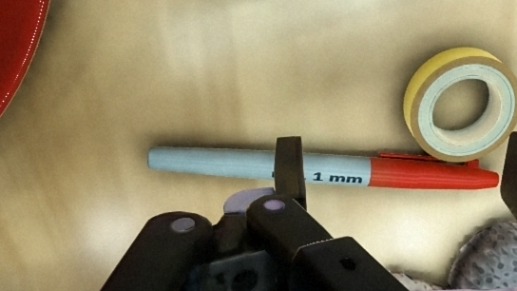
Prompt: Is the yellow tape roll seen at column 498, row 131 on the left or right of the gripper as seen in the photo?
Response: right

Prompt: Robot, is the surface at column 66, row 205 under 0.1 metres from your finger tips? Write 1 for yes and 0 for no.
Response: 0

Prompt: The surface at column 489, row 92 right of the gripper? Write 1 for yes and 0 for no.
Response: 1

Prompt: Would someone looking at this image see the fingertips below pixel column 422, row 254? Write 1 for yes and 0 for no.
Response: 0

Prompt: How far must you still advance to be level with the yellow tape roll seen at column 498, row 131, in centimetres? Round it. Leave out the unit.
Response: 5

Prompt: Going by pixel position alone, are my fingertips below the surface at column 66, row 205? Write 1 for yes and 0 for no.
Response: 0

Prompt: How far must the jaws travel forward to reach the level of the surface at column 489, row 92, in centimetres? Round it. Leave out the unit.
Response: 6

